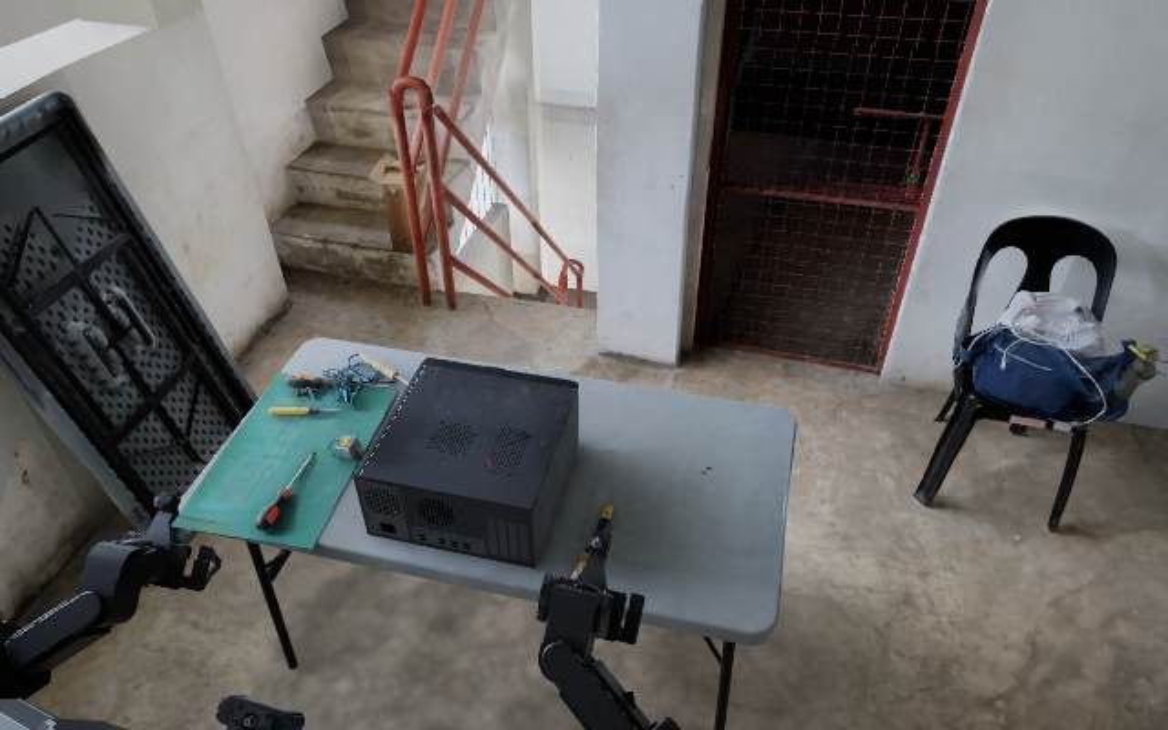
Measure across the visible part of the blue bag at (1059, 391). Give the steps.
Physical size ≈ 19.5 cm
Edges: (1056, 421), (1064, 350)
Apparent size = √((1064 - 1056)² + (421 - 350)²) = 71 px
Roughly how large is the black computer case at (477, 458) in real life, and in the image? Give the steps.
Physical size ≈ 39.0 cm
Edges: (374, 438), (567, 477)
Apparent size = √((567 - 374)² + (477 - 438)²) = 197 px
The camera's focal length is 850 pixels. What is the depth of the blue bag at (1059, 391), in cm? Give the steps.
Distance = focal length × physical size / apparent size = 850 × 19.5 / 71 = 233.5 cm
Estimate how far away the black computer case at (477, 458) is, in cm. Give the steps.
Distance = focal length × physical size / apparent size = 850 × 39.0 / 197 = 168.3 cm
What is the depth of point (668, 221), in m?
2.769
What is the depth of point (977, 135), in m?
2.460
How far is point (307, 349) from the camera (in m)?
2.122
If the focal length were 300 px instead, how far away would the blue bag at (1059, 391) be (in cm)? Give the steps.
Distance = focal length × physical size / apparent size = 300 × 19.5 / 71 = 82.4 cm
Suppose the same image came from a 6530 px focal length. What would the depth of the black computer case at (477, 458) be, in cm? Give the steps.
Distance = focal length × physical size / apparent size = 6530 × 39.0 / 197 = 1292.7 cm
